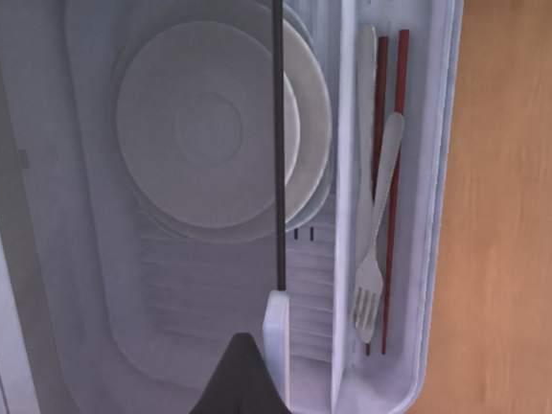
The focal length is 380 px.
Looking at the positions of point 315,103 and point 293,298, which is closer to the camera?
point 315,103

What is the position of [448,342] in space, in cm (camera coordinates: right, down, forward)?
(15.2, 12.0, 35.0)

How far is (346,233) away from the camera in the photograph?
0.306m

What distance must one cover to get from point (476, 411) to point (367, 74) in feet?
1.035

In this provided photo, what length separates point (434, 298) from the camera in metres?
0.343

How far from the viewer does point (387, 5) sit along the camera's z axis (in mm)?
262

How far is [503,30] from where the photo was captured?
0.914 feet

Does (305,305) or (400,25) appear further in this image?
(305,305)

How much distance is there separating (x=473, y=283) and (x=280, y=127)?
30.4 cm

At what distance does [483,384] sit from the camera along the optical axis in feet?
1.154

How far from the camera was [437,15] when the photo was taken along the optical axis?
23.6 centimetres

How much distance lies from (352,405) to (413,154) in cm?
20.4

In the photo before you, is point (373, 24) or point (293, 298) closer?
point (373, 24)

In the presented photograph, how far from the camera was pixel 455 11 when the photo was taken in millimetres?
222

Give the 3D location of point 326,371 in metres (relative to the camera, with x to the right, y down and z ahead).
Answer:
(0.045, 0.148, 0.348)

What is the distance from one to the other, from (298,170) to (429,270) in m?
0.112

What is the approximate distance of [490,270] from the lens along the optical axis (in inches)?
12.77
